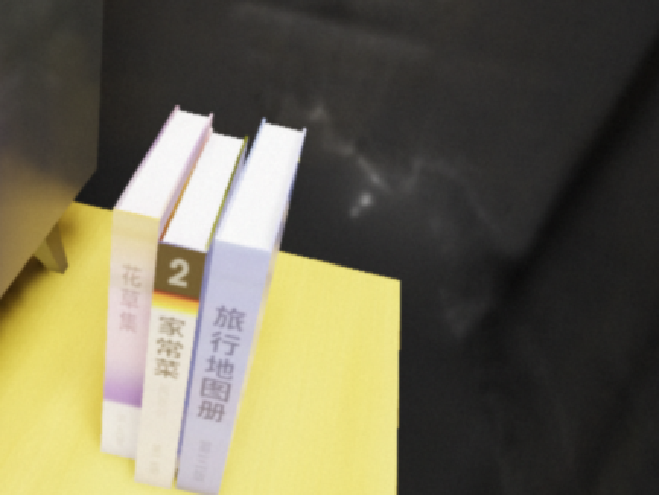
Compute the depth of the blue book at [259, 178] in camera coordinates. Use centimeters.
Answer: 45.4 cm
What's the camera's distance to the spot at pixel [402, 284]? Use centimeters.
Answer: 102.8 cm
If I'm looking through this camera, how far away is the spot at pixel [110, 212]? Use centimeters.
Answer: 77.6 cm
Depth to the spot at pixel [503, 38], please. Use centimeters.
Answer: 80.0 cm
